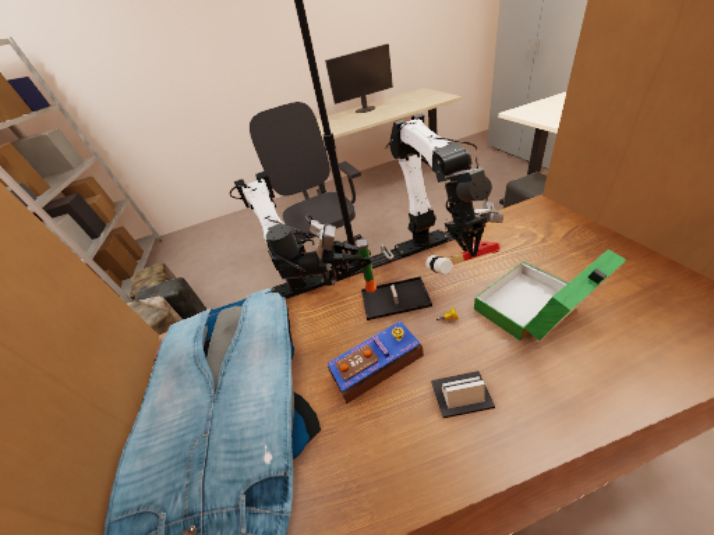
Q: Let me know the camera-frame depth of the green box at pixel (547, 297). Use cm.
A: 87.3 cm
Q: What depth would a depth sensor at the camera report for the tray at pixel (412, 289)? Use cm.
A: 100.4 cm
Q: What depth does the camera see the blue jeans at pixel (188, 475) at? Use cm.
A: 65.5 cm
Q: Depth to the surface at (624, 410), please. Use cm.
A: 63.2 cm
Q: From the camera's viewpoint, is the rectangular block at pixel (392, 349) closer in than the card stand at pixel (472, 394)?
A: no
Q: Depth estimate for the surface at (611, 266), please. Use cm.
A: 67.8 cm
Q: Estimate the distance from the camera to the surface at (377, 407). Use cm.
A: 73.4 cm
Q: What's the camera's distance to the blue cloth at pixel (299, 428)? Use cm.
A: 71.9 cm
